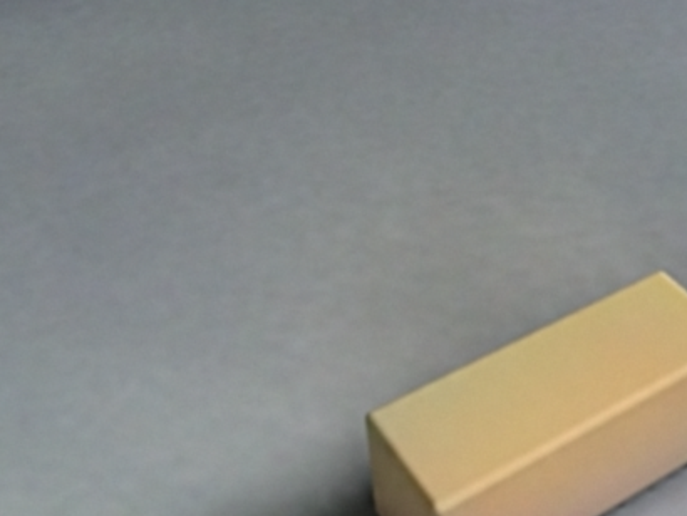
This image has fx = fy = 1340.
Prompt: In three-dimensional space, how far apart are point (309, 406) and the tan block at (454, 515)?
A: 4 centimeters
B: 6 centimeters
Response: B: 6 centimeters

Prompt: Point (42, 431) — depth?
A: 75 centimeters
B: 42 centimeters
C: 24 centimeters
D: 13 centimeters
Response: C: 24 centimeters

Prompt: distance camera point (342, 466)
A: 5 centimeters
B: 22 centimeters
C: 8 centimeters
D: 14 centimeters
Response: B: 22 centimeters

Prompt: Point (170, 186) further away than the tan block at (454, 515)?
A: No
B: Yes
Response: B: Yes

